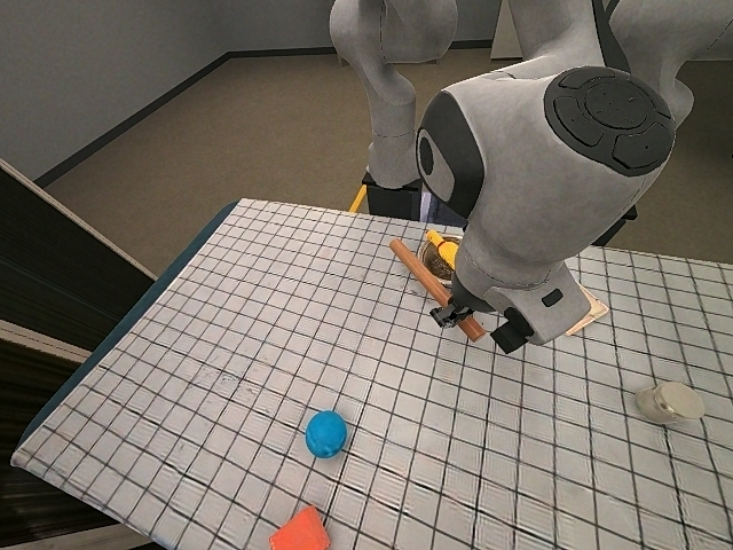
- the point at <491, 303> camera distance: 26.7 cm
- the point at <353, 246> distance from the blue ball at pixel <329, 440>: 41.7 cm
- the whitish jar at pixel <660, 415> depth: 38.0 cm
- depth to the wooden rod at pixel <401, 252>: 51.4 cm
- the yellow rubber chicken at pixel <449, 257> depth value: 53.0 cm
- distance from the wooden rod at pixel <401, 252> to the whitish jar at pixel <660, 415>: 44.4 cm
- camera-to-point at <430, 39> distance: 49.0 cm
